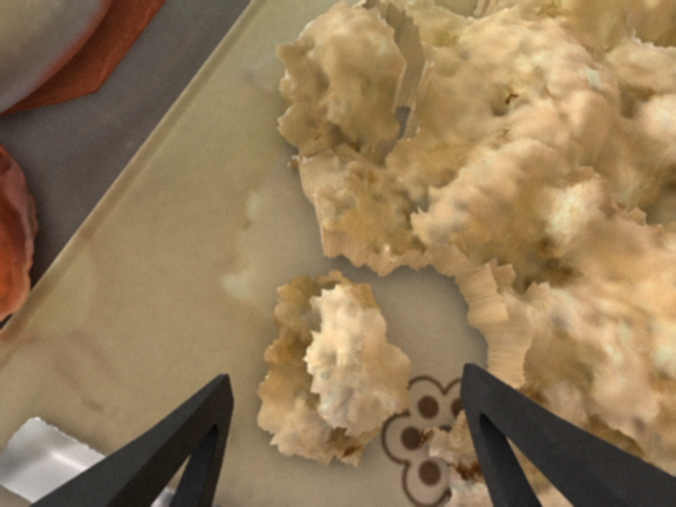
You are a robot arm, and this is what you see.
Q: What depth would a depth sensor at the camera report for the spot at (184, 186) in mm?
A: 184 mm
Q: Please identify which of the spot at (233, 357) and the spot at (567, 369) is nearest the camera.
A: The spot at (567, 369)
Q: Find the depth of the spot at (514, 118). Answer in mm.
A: 154 mm
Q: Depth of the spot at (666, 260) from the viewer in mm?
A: 133 mm
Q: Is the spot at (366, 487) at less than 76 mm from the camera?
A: No
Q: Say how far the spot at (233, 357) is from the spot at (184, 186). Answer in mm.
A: 97 mm
